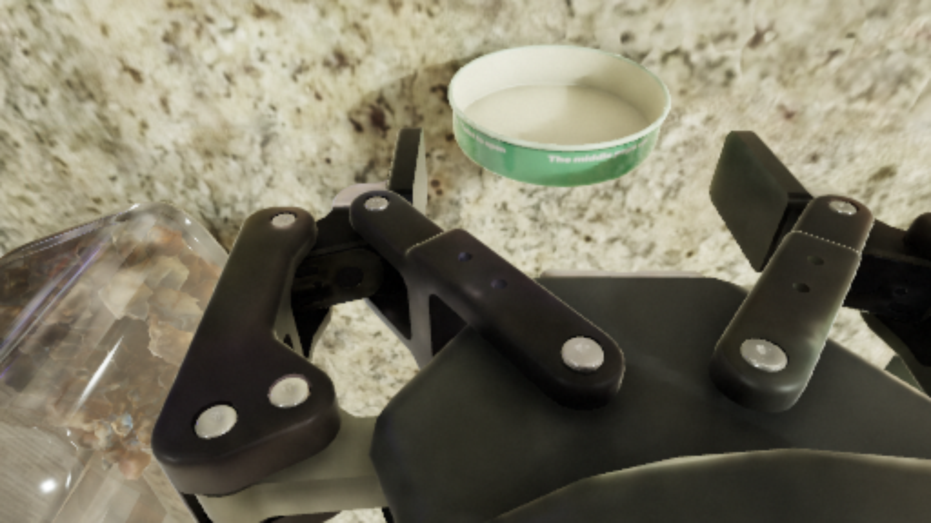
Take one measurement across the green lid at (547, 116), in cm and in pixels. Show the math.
Real span ≈ 6.6 cm
Endpoints: (453, 116), (665, 116)
Apparent span = 665 − 453 = 212 px
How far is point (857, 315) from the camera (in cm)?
29.9
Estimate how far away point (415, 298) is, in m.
0.101
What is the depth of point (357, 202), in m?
0.113
